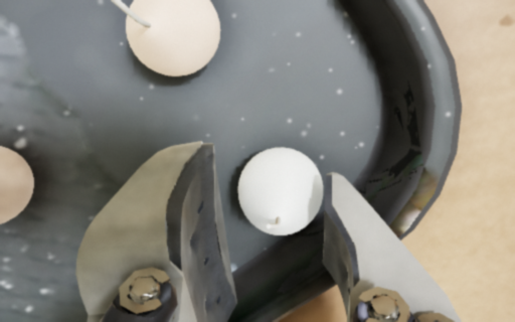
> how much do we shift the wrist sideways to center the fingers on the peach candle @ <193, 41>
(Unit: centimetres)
left 2.2
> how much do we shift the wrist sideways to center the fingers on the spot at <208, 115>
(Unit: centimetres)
left 2.2
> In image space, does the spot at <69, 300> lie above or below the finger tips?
below
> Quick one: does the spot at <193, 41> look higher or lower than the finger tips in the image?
higher
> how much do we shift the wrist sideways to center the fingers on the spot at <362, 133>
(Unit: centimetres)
right 2.6
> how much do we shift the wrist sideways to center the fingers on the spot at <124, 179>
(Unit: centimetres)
left 4.9
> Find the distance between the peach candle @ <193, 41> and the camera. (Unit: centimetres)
11.2
